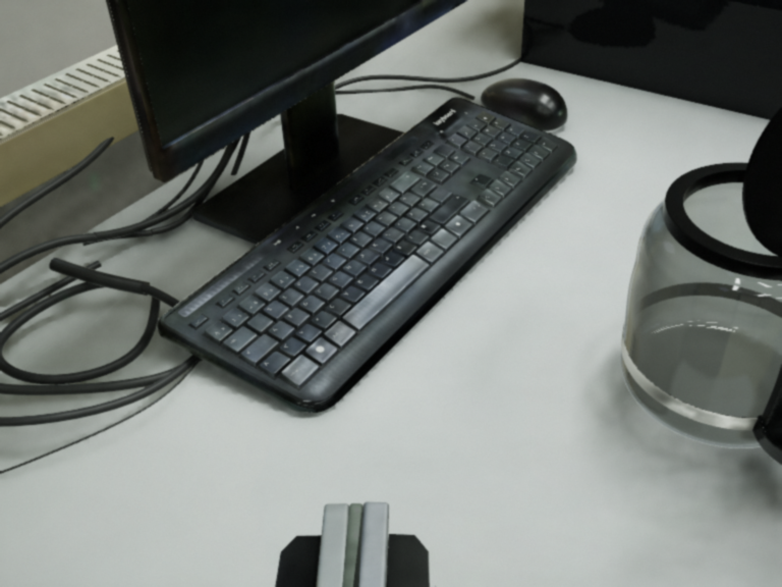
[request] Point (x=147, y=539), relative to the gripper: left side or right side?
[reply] left
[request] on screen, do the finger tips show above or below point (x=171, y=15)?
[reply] below
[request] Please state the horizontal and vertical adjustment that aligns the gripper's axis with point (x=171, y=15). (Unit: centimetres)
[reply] left: 12.7 cm, up: 4.3 cm
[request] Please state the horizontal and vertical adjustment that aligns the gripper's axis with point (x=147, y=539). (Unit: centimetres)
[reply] left: 15.1 cm, down: 26.8 cm
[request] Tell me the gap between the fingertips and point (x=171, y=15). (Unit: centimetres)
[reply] 44.1 cm
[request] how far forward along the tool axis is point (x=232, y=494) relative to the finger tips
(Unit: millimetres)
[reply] 349 mm
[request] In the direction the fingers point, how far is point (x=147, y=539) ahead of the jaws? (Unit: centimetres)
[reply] 31.6 cm
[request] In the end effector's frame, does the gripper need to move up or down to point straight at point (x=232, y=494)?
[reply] down
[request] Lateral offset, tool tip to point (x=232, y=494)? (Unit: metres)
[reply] left: 0.101 m
